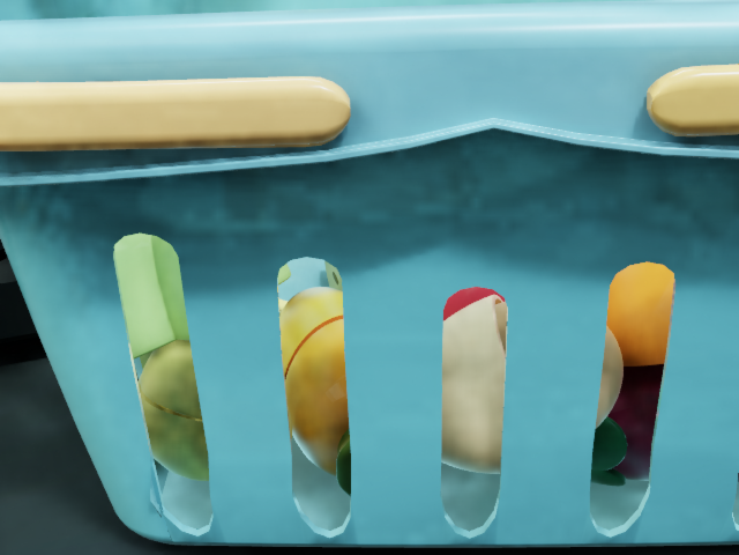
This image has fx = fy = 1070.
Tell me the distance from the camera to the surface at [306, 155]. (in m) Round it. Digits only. 0.18
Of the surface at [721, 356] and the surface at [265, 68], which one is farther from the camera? surface at [721, 356]
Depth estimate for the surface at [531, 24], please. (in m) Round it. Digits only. 0.17
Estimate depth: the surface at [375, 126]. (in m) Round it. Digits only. 0.18
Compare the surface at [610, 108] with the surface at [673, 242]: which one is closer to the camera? surface at [610, 108]
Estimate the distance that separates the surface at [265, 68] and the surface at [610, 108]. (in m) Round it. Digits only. 0.06
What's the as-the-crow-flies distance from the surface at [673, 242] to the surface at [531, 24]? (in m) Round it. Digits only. 0.06
